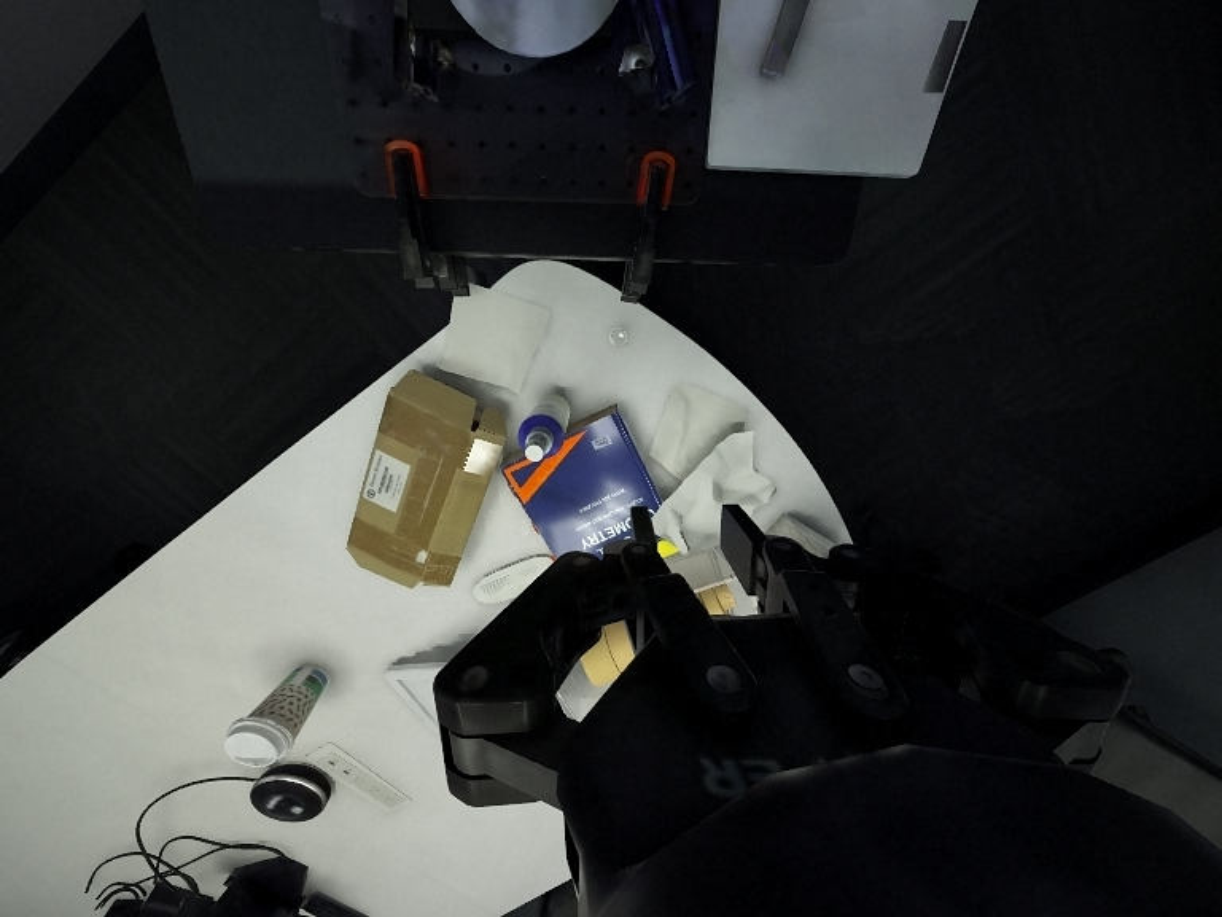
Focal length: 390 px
Question: is the brown cardboard box at x=443, y=472 over 30 centimeters wide
True or false?
Answer: False

Question: is the white tissue at x=495, y=325 over 4.8 centimeters wide
True or false?
Answer: True

Question: How far is the white tissue at x=495, y=325 from me, looking through this camera?
Answer: Looks like 51.1 centimeters.

Question: Depth reading at the bottle at x=538, y=432?
Answer: I'd say 40.1 centimeters.

